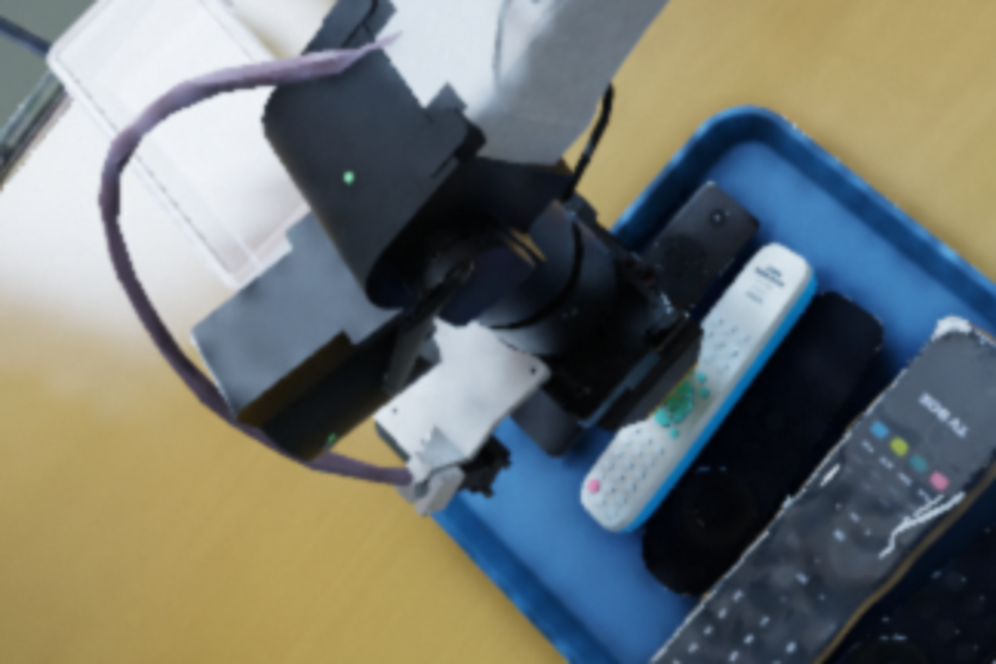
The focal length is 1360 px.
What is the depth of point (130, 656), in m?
0.709
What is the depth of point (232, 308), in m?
0.458
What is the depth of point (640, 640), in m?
0.636
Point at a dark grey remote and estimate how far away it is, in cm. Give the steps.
Location: (917, 490)
Edge pixels: (797, 492), (898, 580)
Span in pixels = √((898 − 797)² + (580 − 492)²) = 134 px
Actual span ≈ 5.7 cm
Depth = focal length × actual span / span in pixels = 1360 × 5.7 / 134 = 57.9 cm
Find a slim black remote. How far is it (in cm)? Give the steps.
Location: (680, 545)
Edge pixels: (664, 583), (854, 302)
Span in pixels = √((854 − 664)² + (583 − 302)²) = 339 px
Actual span ≈ 15.6 cm
Depth = focal length × actual span / span in pixels = 1360 × 15.6 / 339 = 62.6 cm
